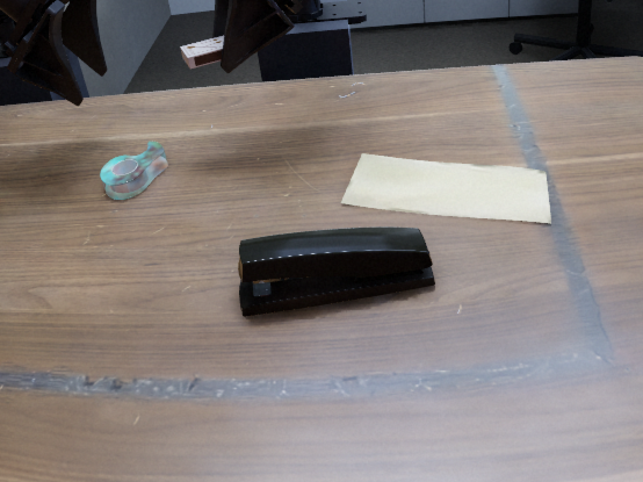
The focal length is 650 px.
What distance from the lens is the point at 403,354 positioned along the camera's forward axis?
47.3 cm

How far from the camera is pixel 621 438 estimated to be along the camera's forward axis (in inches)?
15.48

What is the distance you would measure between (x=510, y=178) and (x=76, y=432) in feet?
1.45

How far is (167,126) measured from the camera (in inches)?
29.66

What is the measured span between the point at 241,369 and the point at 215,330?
4.7 cm

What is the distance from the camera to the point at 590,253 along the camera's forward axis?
1.716 feet

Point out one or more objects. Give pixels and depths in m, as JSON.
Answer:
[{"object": "yellow paper", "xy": [495, 191], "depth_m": 0.598}, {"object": "black stapler", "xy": [368, 257], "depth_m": 0.493}, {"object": "green tape dispenser", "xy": [125, 184], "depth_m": 0.638}]

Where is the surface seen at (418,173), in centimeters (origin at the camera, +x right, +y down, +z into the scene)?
(9.5, -6.5, 63.2)

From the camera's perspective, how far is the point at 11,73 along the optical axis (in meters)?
0.97

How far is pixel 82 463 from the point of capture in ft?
1.38

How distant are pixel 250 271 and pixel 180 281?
95mm

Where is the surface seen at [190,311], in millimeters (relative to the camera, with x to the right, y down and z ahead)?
(-105, 59, 526)

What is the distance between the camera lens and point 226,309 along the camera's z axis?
0.53 meters

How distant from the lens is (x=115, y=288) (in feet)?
1.81
